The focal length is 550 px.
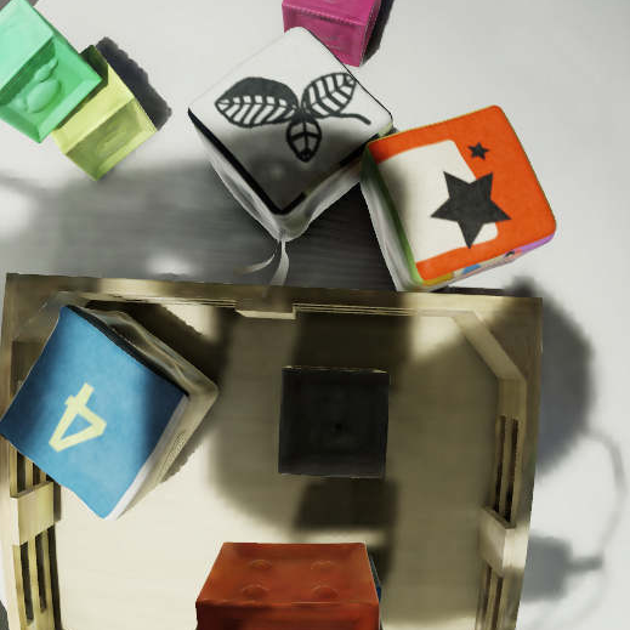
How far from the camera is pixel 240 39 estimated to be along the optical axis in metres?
0.345

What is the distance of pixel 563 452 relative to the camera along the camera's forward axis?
32.6 cm

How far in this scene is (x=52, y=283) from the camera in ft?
0.912

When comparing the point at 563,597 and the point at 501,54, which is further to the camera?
the point at 501,54

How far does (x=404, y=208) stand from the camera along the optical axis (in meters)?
0.255

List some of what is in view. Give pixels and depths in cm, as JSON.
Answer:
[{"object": "green block", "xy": [39, 71], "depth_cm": 24.5}, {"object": "grey block", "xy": [321, 419], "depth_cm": 27.3}, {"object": "orange block", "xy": [276, 614], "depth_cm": 14.4}, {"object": "square toy", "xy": [120, 399], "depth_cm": 24.4}]

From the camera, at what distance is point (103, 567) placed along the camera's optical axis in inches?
12.33

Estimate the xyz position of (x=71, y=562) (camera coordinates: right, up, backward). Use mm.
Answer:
(-161, -165, -313)

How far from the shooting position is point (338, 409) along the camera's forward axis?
10.68 inches

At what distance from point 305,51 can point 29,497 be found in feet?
0.972

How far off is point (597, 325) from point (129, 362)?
0.289 meters

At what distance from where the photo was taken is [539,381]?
0.906 feet

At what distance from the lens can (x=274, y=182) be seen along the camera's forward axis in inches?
10.09

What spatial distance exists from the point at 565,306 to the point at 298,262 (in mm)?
176

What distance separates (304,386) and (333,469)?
4.5cm

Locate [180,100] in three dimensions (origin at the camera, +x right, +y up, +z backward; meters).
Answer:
(-0.092, 0.144, -0.342)
